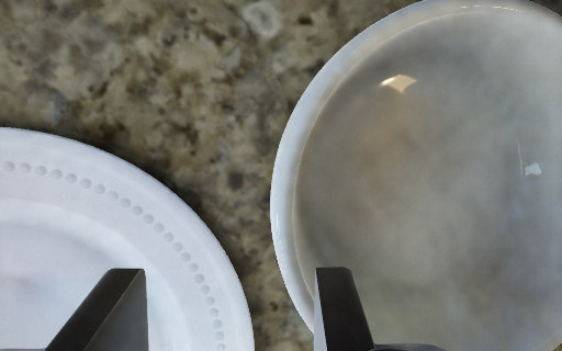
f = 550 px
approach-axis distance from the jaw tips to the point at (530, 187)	113 mm
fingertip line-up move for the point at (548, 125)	right 112 mm, then up 29 mm
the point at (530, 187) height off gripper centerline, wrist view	up 4 mm
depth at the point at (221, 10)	207 mm
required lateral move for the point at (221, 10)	left
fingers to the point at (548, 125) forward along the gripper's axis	105 mm
